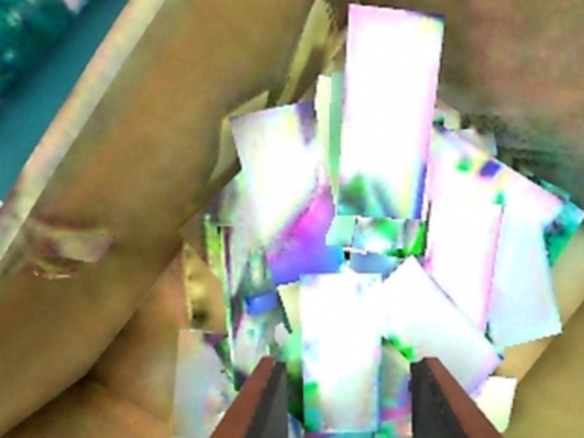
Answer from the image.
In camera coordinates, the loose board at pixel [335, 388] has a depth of 0.09 m.
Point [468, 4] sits 0.09 m from the camera.
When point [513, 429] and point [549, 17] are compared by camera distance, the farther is point [513, 429].
